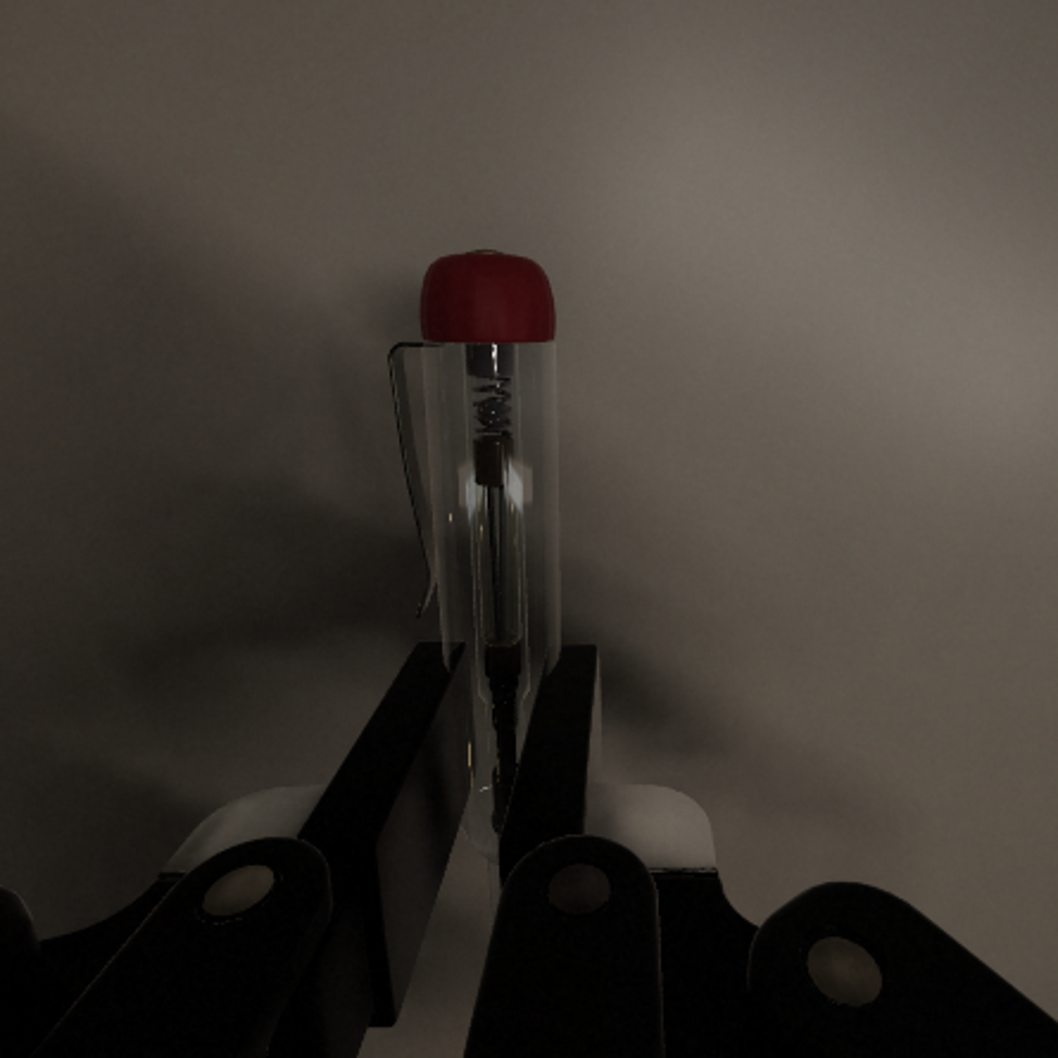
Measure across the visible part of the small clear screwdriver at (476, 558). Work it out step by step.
True size ≈ 7.5 cm
Edge pixels: (470, 252), (483, 858)
Size in pixels = √((483 - 470)² + (858 - 252)²) = 606 px
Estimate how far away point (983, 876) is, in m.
0.159
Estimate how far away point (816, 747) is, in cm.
15.0
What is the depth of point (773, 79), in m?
0.116
